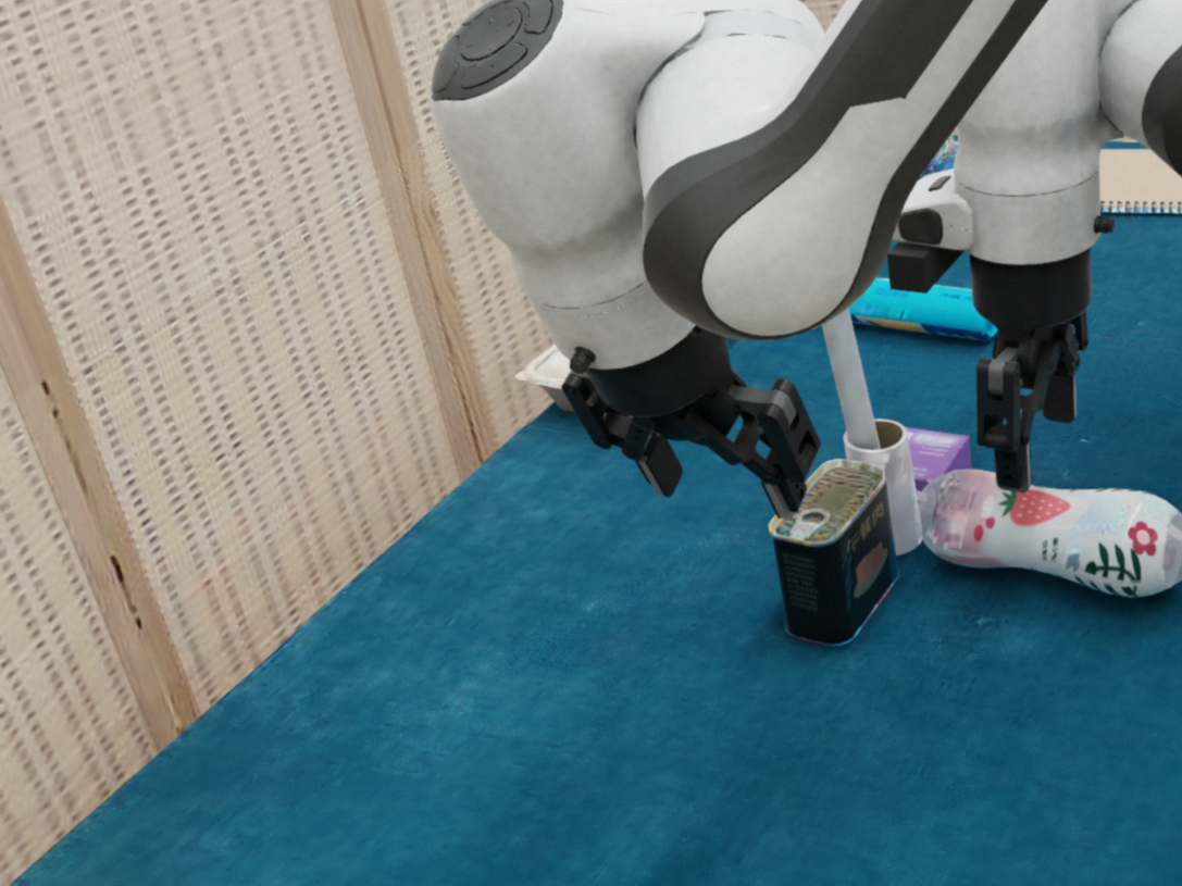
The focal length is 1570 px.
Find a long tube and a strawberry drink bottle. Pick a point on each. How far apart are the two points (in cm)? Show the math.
Long tube: at (835, 340), depth ~ 108.0 cm
Strawberry drink bottle: at (1044, 535), depth ~ 105.7 cm
Offset across the image ~ 19.1 cm
Depth offset = 108.0 - 105.7 = 2.3 cm
Straight-line distance = sqrt(offset across the image**2 + depth offset**2) = sqrt(19.1**2 + 2.3**2) = 19.2 cm
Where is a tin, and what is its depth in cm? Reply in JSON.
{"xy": [851, 594], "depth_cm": 105.8}
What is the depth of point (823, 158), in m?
0.605
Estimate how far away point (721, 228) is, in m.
0.616
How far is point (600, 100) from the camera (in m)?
0.684
